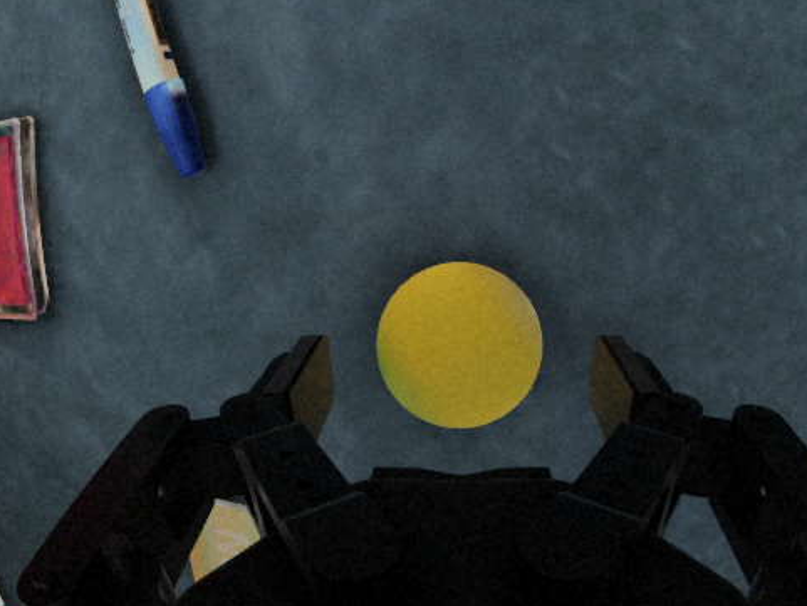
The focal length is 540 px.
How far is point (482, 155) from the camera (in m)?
0.165
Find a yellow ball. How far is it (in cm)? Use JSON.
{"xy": [482, 351], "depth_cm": 14.2}
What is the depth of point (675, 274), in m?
0.184
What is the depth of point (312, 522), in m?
0.066
